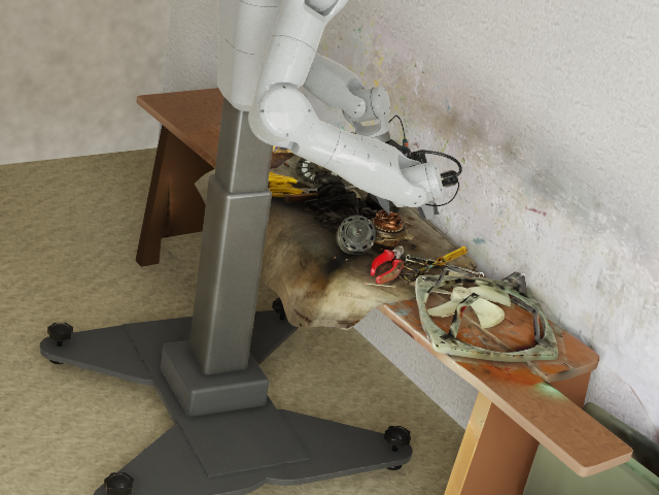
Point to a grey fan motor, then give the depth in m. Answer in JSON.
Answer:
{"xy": [351, 241], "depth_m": 2.917}

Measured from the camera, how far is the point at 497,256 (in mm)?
2987

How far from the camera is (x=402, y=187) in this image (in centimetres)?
241.2

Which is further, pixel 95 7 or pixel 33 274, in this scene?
pixel 95 7

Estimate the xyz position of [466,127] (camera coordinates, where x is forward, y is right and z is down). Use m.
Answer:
(3.019, 0.339, -0.296)

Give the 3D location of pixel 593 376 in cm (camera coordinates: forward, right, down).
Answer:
(277.2, 59.8, 29.3)

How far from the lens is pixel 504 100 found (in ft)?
9.498

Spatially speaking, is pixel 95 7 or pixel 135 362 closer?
pixel 135 362

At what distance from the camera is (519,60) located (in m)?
2.833

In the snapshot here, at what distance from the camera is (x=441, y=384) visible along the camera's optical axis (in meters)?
3.248

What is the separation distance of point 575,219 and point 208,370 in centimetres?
95.0

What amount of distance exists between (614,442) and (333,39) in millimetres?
1519

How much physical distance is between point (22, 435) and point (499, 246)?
122.9cm

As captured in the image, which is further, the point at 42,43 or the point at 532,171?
the point at 42,43

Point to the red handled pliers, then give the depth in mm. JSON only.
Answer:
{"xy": [395, 268], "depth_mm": 2861}

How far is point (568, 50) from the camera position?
2.697m

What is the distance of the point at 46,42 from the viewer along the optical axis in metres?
4.034

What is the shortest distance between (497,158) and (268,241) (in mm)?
599

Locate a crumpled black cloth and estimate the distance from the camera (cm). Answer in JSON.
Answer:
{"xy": [332, 215], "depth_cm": 307.3}

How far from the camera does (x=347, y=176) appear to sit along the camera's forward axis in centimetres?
240.8
